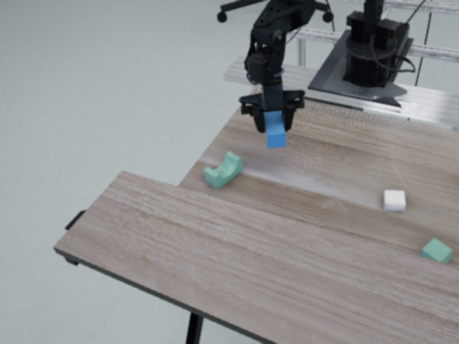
What's the camera depth reading for the small white block at column 398, row 202 in centimetres? Roughly is fine. Number only.
74
Determine whether the small white block at column 398, row 202 is narrower than 5cm.
yep
How far is the small white block at column 398, row 202 to the green arch block at column 229, row 167 in centimetres? Roughly is fine. Number only.
28
